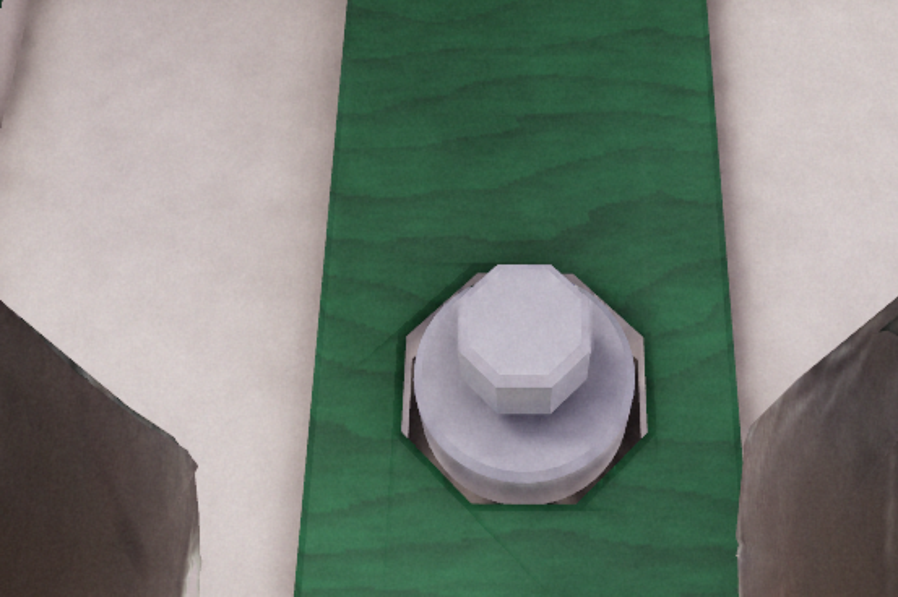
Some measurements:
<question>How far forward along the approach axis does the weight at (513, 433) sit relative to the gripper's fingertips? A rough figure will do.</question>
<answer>5 cm</answer>
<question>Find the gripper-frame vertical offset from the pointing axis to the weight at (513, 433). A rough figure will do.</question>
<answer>3 cm down</answer>
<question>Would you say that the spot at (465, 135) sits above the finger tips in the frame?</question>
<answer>yes</answer>
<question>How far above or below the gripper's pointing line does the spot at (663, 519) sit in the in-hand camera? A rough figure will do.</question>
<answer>4 cm down</answer>
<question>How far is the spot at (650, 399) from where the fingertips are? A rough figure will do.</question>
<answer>7 cm</answer>
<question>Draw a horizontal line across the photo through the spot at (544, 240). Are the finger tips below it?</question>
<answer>yes</answer>
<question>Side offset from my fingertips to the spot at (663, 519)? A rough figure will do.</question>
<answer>2 cm to the right</answer>
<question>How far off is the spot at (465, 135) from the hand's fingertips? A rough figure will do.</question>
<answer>8 cm</answer>
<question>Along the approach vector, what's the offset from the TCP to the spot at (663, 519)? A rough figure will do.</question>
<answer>4 cm</answer>
